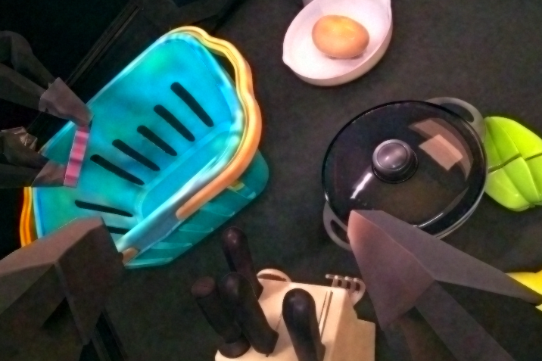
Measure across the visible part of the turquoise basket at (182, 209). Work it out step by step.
True span: about 19.3 cm
Opposite edges: (89, 100), (205, 237)
Apparent span = sqrt((205 - 89)^2 + (237 - 100)^2) = 180 px
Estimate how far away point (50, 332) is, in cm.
7.7
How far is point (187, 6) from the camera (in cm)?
51.1
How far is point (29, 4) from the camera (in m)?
0.571
